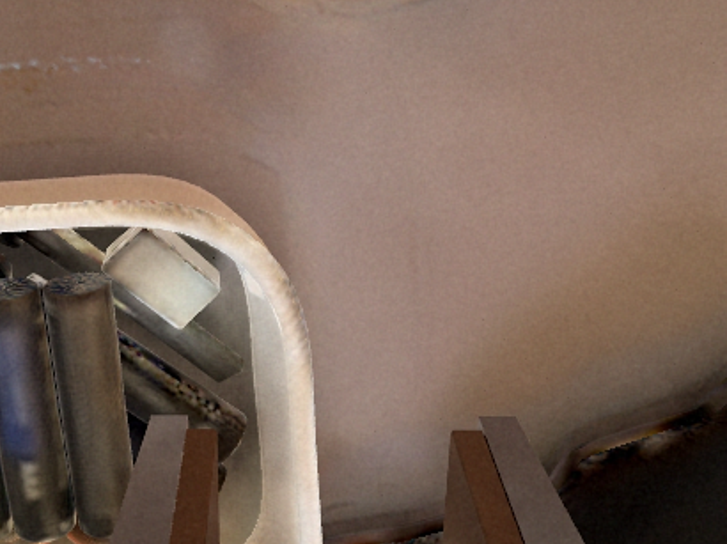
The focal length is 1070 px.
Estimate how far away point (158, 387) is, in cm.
17.3
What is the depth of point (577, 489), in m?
0.19
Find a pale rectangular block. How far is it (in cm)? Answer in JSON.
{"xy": [165, 268], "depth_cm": 16.2}
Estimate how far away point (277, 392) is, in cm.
15.6
